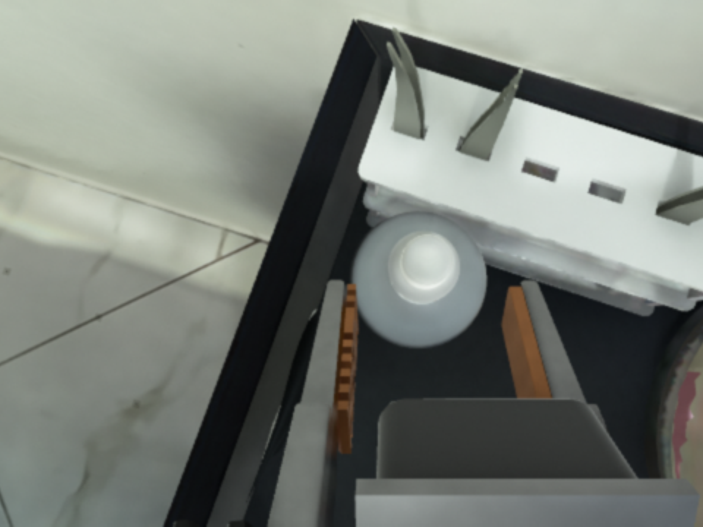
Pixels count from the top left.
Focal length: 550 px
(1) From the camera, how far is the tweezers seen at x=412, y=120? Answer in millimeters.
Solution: That's 161mm.
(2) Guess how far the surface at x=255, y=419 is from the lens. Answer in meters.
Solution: About 0.186m from the camera.
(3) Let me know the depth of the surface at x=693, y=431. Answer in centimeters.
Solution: Roughly 19.0cm.
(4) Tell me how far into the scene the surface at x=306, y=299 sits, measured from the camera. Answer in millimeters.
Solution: The surface at x=306, y=299 sits about 207mm away.
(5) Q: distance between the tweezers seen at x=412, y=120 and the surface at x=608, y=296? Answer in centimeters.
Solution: About 13.0cm, straight-line.
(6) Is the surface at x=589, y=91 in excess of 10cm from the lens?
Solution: yes
